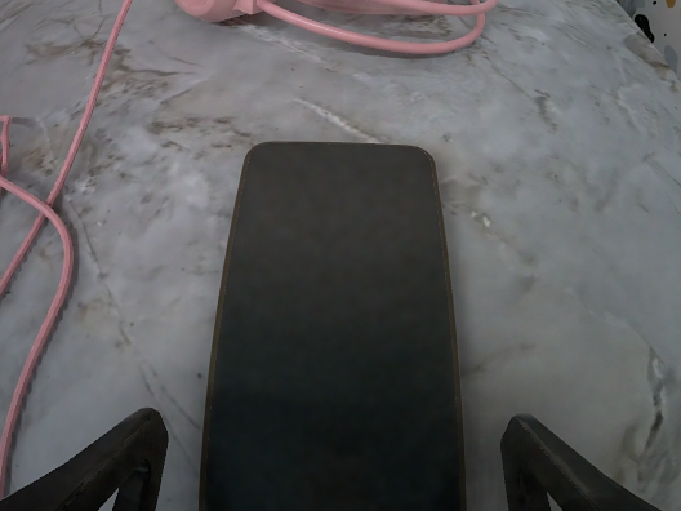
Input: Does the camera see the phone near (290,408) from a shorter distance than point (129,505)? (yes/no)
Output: no
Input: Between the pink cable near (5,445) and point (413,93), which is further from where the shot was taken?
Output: point (413,93)
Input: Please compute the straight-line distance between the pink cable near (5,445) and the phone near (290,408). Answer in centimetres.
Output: 11.0 centimetres
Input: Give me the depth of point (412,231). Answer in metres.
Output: 0.141 metres
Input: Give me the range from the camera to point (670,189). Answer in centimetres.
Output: 17.3 centimetres
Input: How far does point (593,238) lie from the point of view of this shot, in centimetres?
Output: 15.5 centimetres
